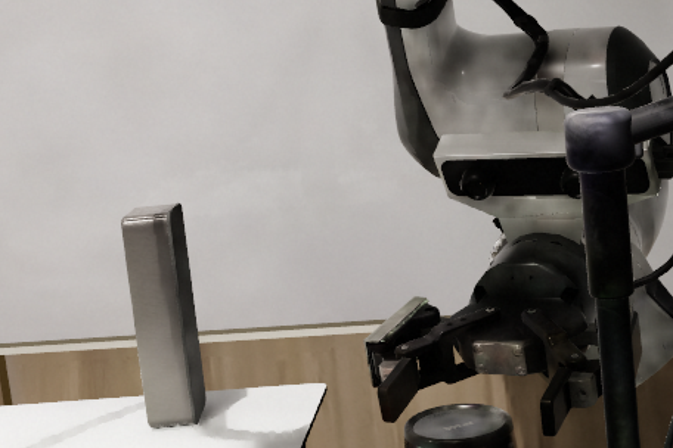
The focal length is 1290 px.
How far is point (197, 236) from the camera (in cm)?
111.3
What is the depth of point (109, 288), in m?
1.133
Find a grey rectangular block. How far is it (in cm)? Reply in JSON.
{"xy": [174, 323], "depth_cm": 74.6}
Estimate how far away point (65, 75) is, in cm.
109.8
